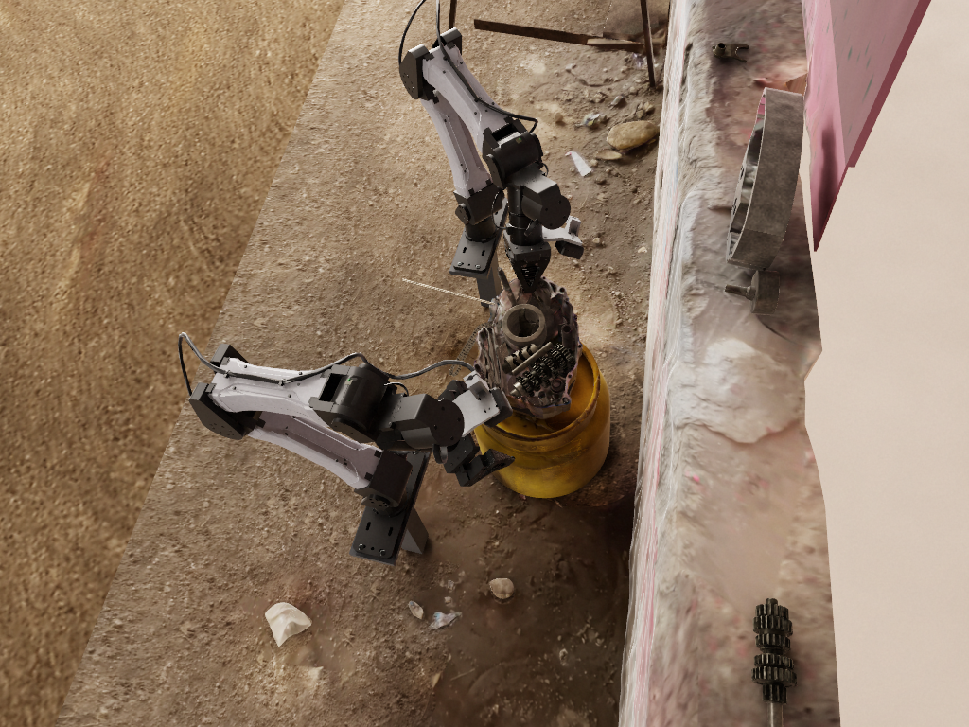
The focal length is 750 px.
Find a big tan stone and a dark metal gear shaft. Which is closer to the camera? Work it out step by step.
Big tan stone: pixel (621, 137), depth ≈ 193.8 cm
Dark metal gear shaft: pixel (770, 662), depth ≈ 77.4 cm
Depths: 77.4 < 193.8
Answer: dark metal gear shaft
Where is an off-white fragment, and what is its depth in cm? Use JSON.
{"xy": [278, 616], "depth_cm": 143.9}
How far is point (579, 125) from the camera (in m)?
2.06
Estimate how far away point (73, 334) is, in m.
1.86
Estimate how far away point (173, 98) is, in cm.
227.1
